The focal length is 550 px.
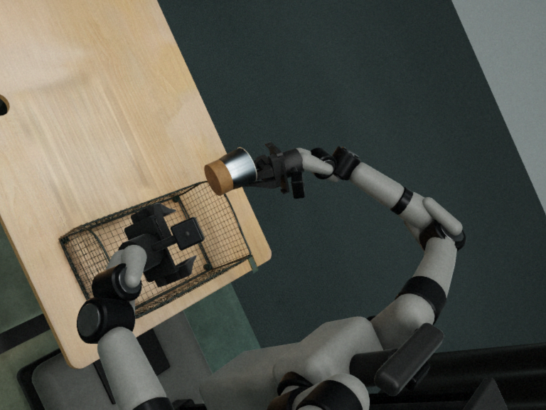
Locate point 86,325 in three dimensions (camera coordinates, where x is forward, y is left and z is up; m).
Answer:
(0.778, 0.261, -0.168)

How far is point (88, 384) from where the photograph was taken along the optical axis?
1481mm

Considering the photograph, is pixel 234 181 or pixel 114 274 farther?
pixel 234 181

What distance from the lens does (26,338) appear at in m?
1.566

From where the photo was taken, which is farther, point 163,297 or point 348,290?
point 348,290

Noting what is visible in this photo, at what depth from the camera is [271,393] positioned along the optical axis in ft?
3.439

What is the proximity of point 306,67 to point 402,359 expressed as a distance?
2.146 metres

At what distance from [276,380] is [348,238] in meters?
1.674

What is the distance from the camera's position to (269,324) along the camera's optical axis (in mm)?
2175

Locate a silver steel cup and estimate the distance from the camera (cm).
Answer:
(244, 169), 110.6 cm

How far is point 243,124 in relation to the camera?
2.396 m

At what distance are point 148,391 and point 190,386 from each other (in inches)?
39.77

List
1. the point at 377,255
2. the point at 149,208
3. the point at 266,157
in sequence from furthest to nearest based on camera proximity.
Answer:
the point at 377,255 > the point at 266,157 > the point at 149,208

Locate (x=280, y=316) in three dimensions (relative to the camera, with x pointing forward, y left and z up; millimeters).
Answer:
(2222, -31, -450)

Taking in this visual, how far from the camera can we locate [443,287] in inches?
42.55

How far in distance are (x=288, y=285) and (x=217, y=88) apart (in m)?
0.890

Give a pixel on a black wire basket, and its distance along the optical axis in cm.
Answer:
(63, 240), 110.9 cm

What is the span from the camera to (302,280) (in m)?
2.358

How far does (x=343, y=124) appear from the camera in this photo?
2.870 m
